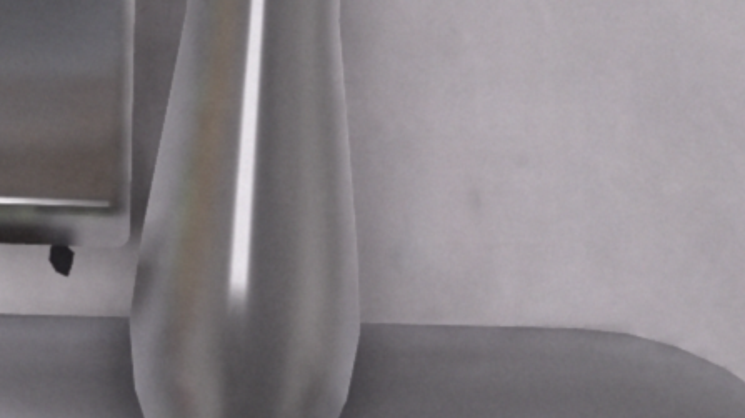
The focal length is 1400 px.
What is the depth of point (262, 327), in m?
0.09
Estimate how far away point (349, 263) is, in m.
0.10
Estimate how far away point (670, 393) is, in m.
0.12
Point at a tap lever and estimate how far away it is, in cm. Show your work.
Location: (214, 302)
Endpoints: (150, 194), (353, 194)
Apparent size = 353 − 150 = 203 px
Physical size ≈ 1.4 cm
Distance = focal length × physical size / apparent size = 1400 × 1.4 / 203 = 9.7 cm
